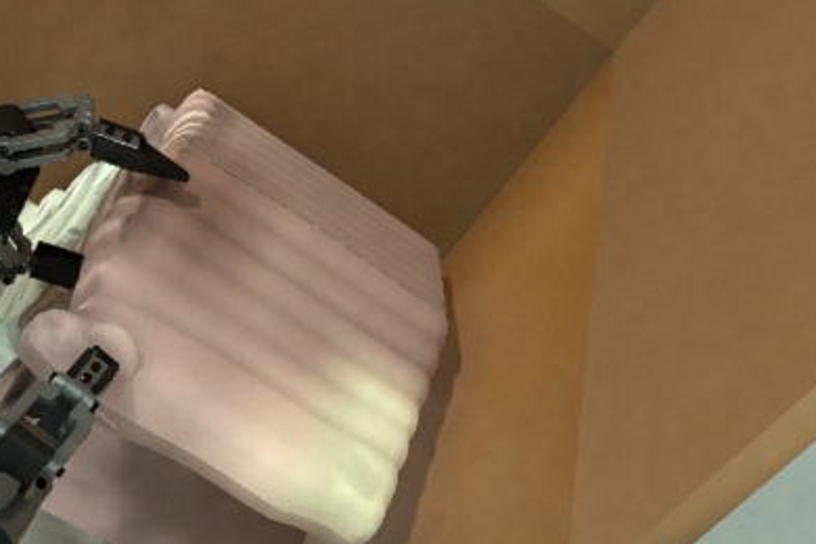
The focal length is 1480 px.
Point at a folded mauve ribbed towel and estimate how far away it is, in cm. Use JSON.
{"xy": [275, 400], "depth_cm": 82.7}
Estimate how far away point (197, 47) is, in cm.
110.9
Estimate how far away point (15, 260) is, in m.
0.89
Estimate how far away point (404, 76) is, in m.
1.10
